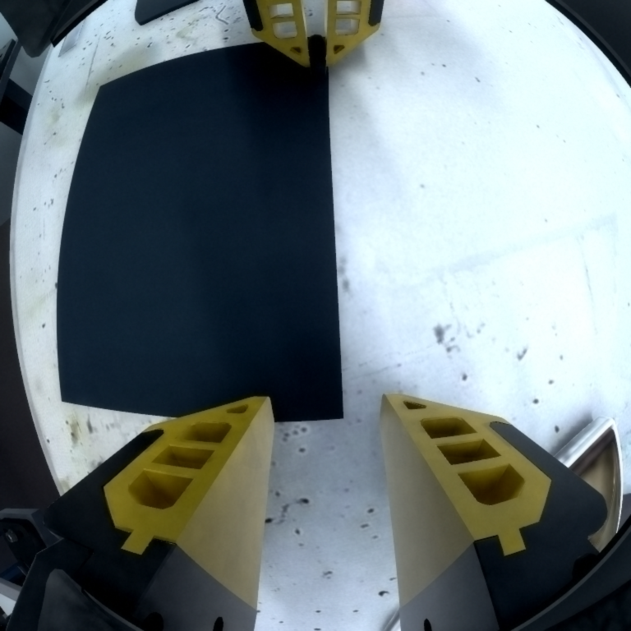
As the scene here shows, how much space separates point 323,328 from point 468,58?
0.194 m

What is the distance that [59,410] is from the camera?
0.136 meters

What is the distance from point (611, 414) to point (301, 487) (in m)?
0.188

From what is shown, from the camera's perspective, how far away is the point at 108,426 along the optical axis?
0.441 ft

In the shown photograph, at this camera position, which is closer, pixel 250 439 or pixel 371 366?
pixel 250 439

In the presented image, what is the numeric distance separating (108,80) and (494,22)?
11.57 inches

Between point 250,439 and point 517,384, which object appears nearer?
point 250,439

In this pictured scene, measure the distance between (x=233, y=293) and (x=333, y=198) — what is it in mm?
61

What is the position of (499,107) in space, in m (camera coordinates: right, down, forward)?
(0.108, -0.122, 0.132)

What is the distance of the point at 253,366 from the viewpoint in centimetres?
13.1

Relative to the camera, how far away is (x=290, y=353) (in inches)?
5.13

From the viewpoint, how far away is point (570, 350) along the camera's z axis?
125mm

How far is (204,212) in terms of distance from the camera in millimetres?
135

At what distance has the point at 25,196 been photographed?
0.144m

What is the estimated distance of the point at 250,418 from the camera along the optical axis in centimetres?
7.4

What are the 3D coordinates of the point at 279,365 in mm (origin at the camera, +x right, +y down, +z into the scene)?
(-15, 21, 130)

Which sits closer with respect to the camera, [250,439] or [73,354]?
[250,439]
